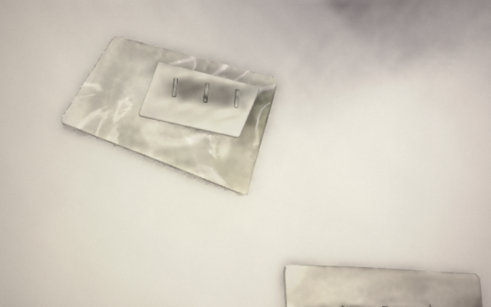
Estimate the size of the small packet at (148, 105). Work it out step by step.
Physical size ≈ 12.5 cm
Edge pixels: (80, 87), (262, 137)
Size in the image = √((262 − 80)² + (137 − 87)²) = 189 px
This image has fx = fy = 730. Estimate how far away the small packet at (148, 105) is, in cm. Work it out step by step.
Depth = focal length × physical size / size in the image = 730 × 12.5 / 189 = 48.3 cm
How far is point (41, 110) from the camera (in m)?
0.48
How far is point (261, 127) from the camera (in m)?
0.48
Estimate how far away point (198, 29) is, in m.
0.50
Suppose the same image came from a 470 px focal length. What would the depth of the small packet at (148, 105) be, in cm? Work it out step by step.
Depth = focal length × physical size / size in the image = 470 × 12.5 / 189 = 31.1 cm
